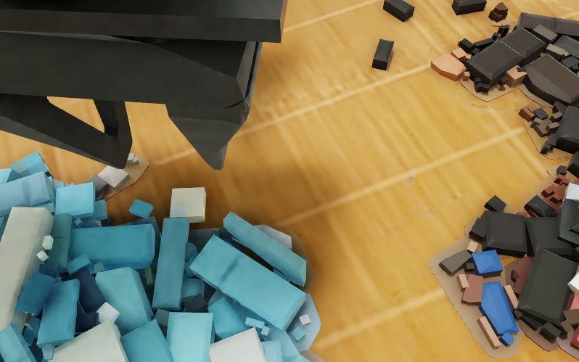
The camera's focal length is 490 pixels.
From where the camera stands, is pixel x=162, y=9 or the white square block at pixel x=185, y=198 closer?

pixel x=162, y=9

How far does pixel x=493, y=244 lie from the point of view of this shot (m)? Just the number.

0.212

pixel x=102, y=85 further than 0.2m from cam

no

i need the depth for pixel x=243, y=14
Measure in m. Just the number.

0.093

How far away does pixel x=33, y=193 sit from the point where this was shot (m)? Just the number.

0.215

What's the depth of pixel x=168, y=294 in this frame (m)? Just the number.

0.197

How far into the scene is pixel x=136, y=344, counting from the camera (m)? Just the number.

0.181

